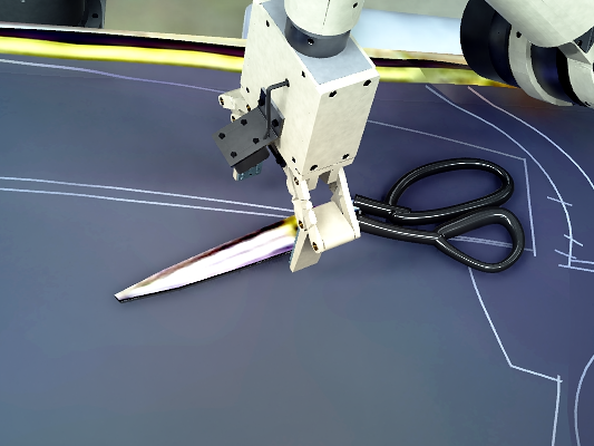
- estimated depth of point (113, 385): 70 cm
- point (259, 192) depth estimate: 81 cm
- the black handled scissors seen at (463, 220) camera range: 81 cm
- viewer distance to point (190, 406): 70 cm
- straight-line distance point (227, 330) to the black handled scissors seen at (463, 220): 20 cm
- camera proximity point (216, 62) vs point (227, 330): point (227, 330)
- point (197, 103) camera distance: 85 cm
